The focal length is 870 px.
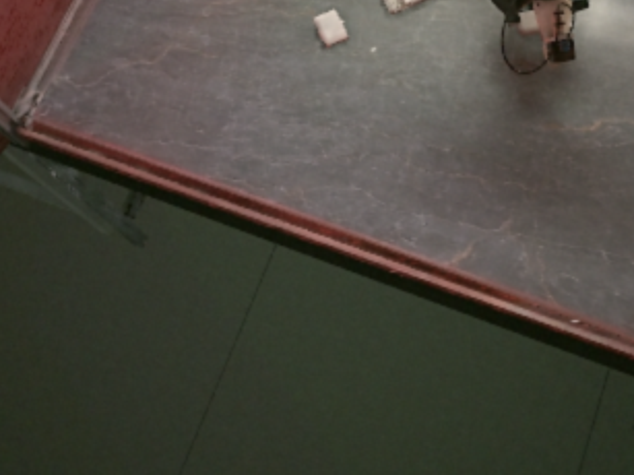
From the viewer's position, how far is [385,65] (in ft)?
4.261

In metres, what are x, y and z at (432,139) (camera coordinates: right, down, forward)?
(0.170, -0.145, 1.263)

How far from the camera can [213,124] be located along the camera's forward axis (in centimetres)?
129.7

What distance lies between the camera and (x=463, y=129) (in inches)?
49.72

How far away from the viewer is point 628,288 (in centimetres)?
118.7

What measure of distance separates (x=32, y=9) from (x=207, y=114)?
324 millimetres

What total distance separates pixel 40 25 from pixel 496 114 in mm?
730

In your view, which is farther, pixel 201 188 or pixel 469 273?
pixel 201 188

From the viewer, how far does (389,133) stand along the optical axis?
127.1cm

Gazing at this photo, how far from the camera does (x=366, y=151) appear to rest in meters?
1.267

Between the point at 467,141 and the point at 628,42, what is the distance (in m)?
0.292

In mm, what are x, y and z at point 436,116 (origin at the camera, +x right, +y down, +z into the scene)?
(178, -180, 1271)

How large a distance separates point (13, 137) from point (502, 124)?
760mm

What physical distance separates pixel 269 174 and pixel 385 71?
0.237 metres

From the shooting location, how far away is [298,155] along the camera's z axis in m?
1.274

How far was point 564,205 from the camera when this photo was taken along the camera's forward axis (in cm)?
122.2

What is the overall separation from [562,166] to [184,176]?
55.5 centimetres

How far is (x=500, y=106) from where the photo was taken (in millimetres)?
1267

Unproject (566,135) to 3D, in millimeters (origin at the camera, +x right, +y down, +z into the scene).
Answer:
(365, -150, 1247)
